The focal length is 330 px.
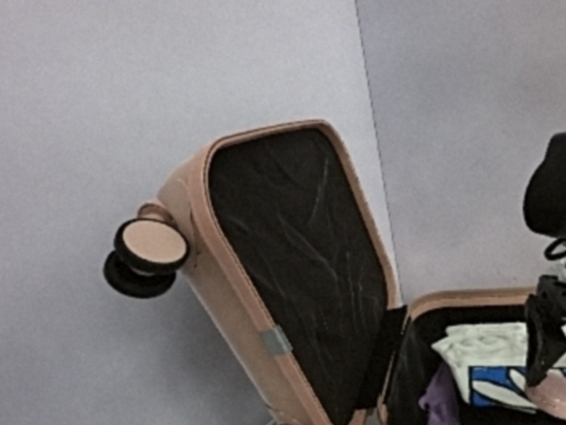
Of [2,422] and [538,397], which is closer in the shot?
[538,397]

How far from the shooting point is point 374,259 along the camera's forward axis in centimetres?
67.1

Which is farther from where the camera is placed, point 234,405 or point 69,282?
point 234,405

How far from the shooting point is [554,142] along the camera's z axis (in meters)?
0.198

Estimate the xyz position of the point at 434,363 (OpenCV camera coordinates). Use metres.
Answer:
(0.299, 0.295, 0.545)

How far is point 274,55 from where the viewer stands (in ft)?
2.230

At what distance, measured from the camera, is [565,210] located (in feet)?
0.566

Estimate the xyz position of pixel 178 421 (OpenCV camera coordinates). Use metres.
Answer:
(-0.148, 0.328, 0.516)

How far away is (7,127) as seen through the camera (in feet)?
1.511

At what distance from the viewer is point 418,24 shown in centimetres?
72.6

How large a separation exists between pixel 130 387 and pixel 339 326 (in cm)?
30.0

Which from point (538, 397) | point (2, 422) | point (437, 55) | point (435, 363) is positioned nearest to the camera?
point (538, 397)

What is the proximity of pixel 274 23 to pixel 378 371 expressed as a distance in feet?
2.096

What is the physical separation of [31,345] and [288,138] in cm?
40.3

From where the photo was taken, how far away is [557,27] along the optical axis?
0.534 metres

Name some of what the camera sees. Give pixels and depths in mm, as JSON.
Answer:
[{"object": "pink luggage", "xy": [255, 256], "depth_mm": 383}, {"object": "pink round cosmetic compact", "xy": [558, 395], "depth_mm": 225}]

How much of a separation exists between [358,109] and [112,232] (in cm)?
58.3

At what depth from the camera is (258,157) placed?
443mm
